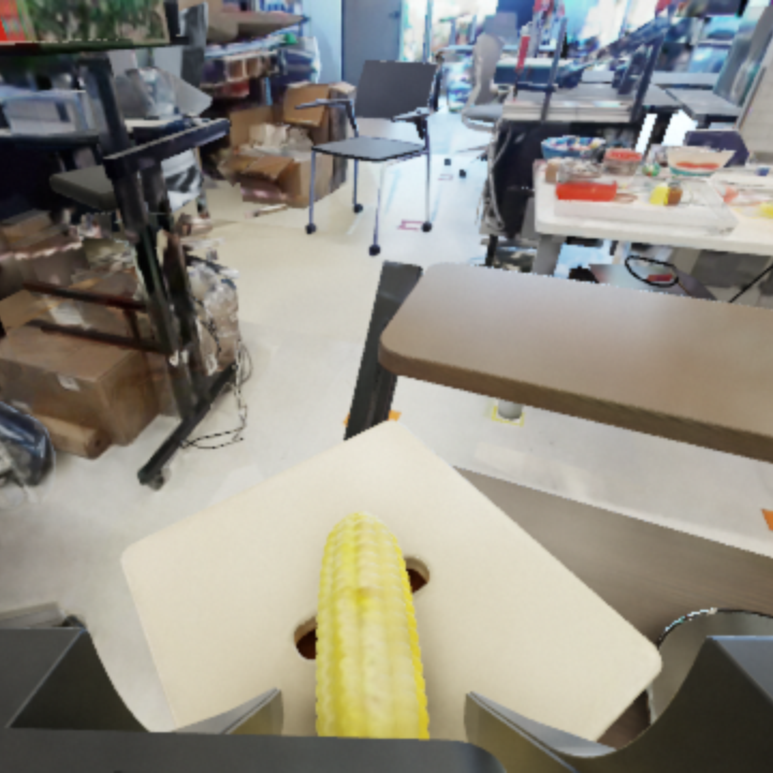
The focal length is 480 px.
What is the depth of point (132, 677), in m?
0.907
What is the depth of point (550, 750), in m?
0.082
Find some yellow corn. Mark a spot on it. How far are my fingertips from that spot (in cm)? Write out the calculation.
Where the fingertips would meet: at (372, 702), depth ≈ 14.1 cm
Yellow corn: at (372, 621), depth ≈ 14.4 cm
Ahead = object depth - fingertip depth = 14.4 - 14.1 = 0.3 cm
Right of the fingertips ≈ 0.0 cm
Down from the fingertips ≈ -2.3 cm
Total distance = √(ahead² + right² + down²) = √(0.3² + 0.0² + (-2.3)²) = 2.3 cm
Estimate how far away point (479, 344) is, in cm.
29.0
